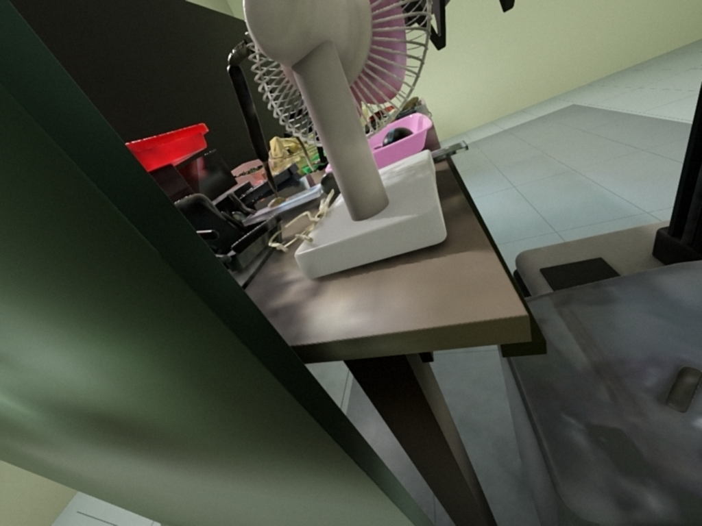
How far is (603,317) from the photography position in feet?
1.018

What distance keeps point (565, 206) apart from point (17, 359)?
1.751m

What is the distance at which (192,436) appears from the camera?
0.220 meters

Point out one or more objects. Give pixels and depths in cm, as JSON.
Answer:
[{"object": "white desk fan", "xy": [314, 42], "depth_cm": 20.0}, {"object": "red tray", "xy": [159, 148], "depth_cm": 40.5}]

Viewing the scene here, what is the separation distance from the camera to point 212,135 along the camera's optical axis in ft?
3.188

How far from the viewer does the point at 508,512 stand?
553 millimetres

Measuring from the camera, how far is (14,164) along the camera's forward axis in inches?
3.29

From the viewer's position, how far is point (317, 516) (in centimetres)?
32.1

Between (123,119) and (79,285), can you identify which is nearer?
(79,285)

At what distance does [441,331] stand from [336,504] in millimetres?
251

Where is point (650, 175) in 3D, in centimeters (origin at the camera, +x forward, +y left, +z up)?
(121.5, -141.6, 41.3)

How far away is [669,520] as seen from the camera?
0.186 meters

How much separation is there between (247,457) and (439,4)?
563 mm

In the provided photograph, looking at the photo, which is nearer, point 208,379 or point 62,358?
point 208,379

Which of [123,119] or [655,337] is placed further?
[123,119]

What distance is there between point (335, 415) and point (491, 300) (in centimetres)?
12.6

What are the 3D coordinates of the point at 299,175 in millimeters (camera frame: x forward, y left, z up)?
(514, 102, 175)

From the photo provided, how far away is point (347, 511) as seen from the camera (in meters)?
0.278
